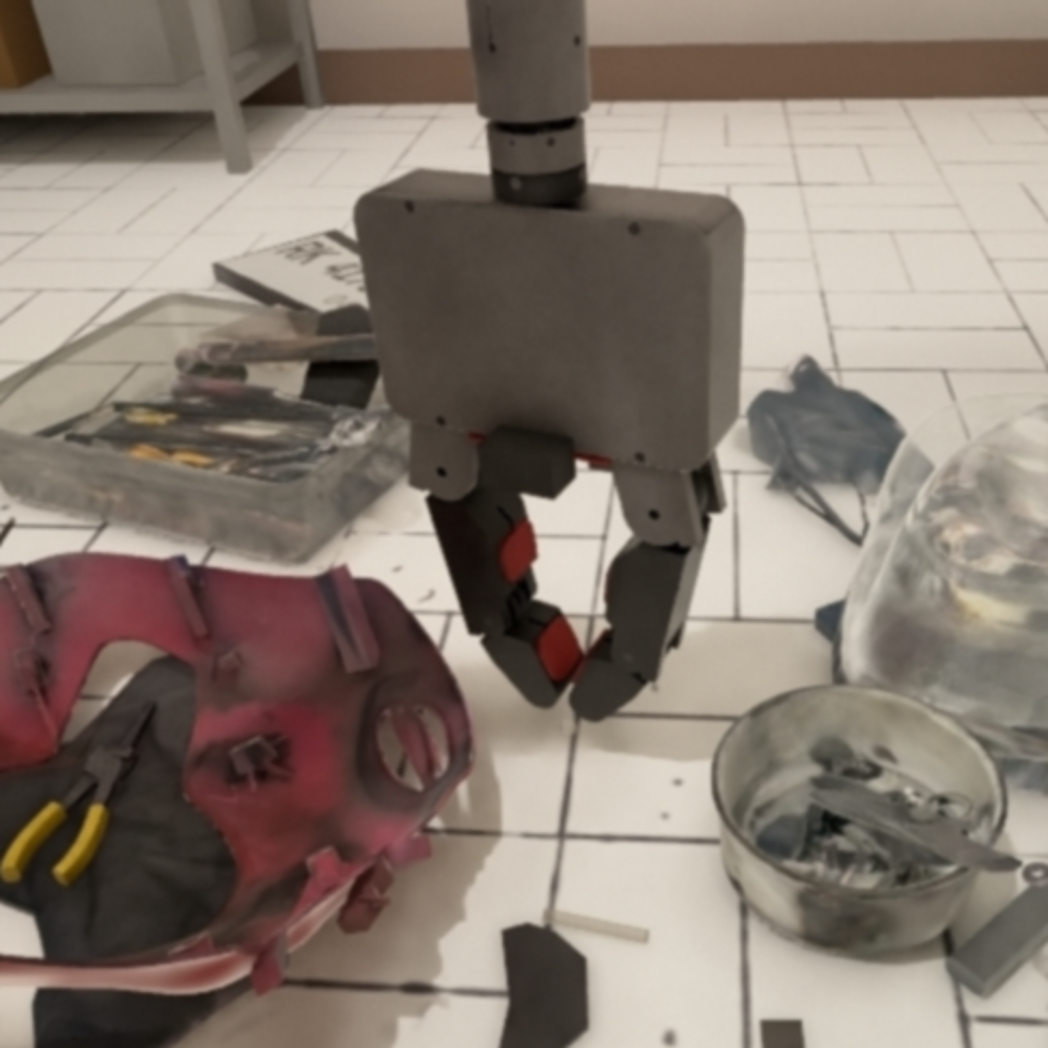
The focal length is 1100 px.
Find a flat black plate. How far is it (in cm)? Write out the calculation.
Pixel: (531, 986)
Opposite edges: (509, 1000), (588, 1001)
Size in pixels = √((588 − 509)² + (1001 − 1000)²) = 79 px
Real size ≈ 3.7 cm
Distance from the camera = focal length × real size ÷ size in pixels = 1100 × 3.7 ÷ 79 = 51.5 cm
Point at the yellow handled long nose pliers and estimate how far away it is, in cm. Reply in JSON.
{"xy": [100, 770], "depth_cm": 62.8}
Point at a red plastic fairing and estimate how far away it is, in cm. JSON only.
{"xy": [283, 665], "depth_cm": 68.4}
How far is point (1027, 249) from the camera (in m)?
1.31
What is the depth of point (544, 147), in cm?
45.5
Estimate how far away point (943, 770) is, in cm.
60.1
